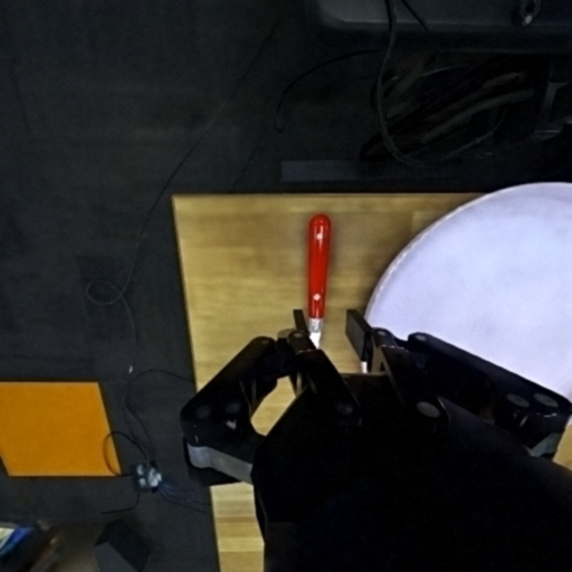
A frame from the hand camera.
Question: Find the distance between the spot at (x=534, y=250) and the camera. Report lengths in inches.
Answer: 7.3 in

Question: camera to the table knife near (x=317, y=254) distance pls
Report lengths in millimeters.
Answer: 176 mm

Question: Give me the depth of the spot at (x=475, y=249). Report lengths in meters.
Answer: 0.184 m

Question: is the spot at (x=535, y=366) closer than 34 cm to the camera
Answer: Yes

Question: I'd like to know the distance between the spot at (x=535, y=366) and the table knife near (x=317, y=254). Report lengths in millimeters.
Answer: 242 mm

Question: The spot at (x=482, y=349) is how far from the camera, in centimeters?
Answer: 20.9 cm

